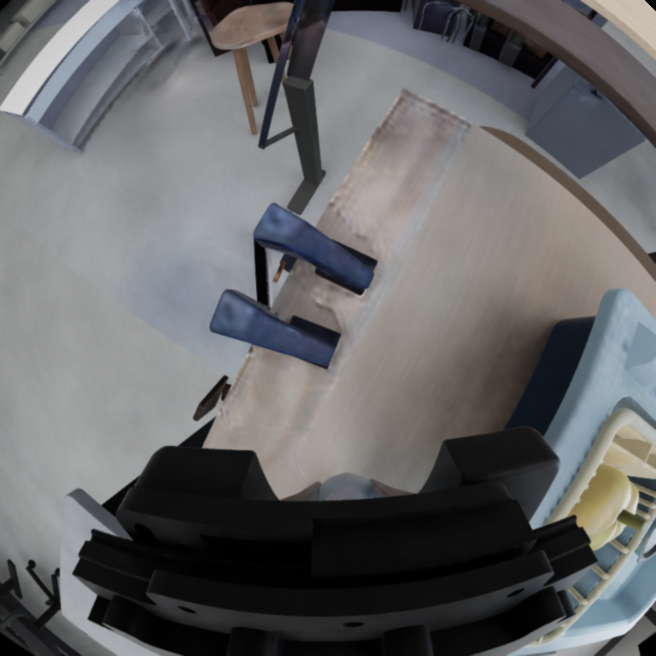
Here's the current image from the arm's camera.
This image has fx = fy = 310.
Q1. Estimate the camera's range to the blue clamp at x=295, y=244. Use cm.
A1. 15.7

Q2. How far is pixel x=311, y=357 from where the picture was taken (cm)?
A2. 17.7

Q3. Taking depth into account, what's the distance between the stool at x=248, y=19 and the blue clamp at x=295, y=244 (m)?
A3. 0.792

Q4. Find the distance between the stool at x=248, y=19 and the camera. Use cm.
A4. 47.8

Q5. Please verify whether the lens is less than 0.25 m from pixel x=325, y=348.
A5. yes

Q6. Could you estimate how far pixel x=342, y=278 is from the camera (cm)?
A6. 18.0

